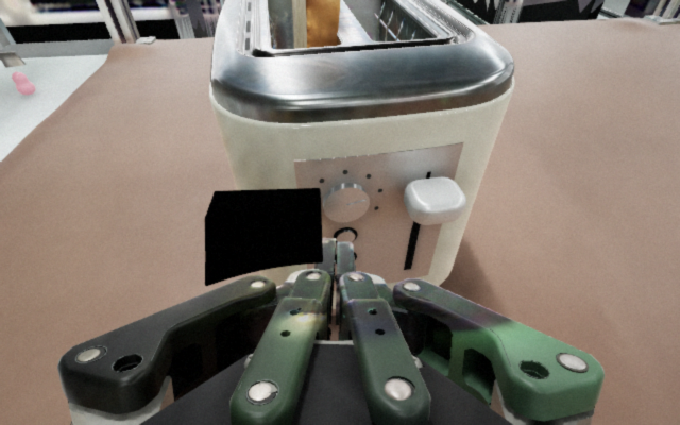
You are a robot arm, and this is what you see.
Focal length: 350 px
range to pixel 428,236 = 0.21 m
distance from pixel 525,369 to pixel 638,194 = 0.39 m
depth offset pixel 638,194 relative to pixel 525,369 = 0.28 m
less depth (pixel 395,58 vs pixel 553,217) = pixel 395,58
lens-to-pixel 152,31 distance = 1.29 m
estimated depth of pixel 162,315 = 0.10 m
